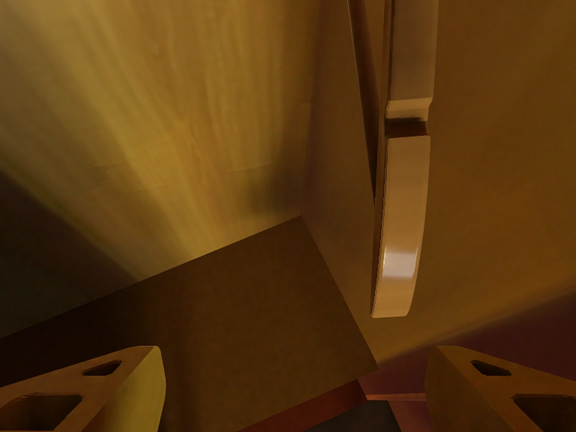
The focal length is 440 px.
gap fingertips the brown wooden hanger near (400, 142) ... 8.0 centimeters
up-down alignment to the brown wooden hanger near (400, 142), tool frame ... 2.7 centimeters up
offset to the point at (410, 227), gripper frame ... 3.9 centimeters right, 0.0 centimeters up, 5.9 centimeters forward
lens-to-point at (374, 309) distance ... 16.3 centimeters
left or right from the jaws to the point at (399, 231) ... right
